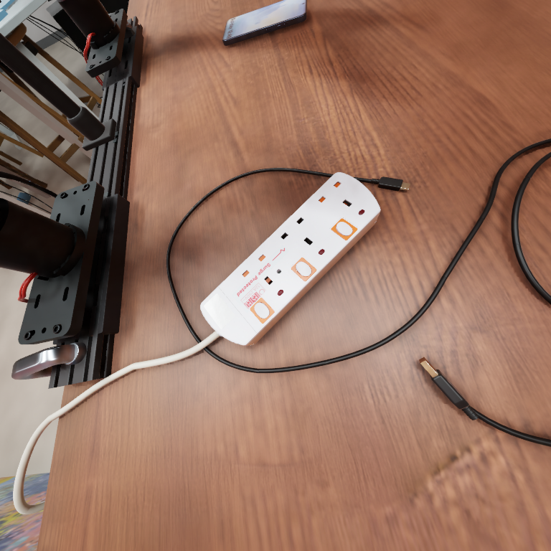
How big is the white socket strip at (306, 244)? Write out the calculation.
True span: about 19.9 cm
Edges: (217, 333), (365, 186)
Span in the image = sqrt((365 - 217)^2 + (333 - 186)^2) = 209 px
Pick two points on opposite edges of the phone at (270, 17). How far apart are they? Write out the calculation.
True span: about 15.7 cm
Edges: (223, 32), (307, 6)
Span in the image = sqrt((307 - 223)^2 + (32 - 6)^2) = 88 px
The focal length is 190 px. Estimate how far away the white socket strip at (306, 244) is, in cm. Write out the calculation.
Depth = focal length * true span / span in the image = 190 * 19.9 / 209 = 18.1 cm
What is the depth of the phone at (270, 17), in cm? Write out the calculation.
Depth = focal length * true span / span in the image = 190 * 15.7 / 88 = 33.9 cm
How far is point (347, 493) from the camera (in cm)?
14.7
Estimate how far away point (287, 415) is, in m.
0.17
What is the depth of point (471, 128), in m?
0.21
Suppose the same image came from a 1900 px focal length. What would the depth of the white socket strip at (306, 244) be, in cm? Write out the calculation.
Depth = focal length * true span / span in the image = 1900 * 19.9 / 209 = 180.9 cm
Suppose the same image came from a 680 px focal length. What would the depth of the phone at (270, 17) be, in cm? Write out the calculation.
Depth = focal length * true span / span in the image = 680 * 15.7 / 88 = 121.3 cm
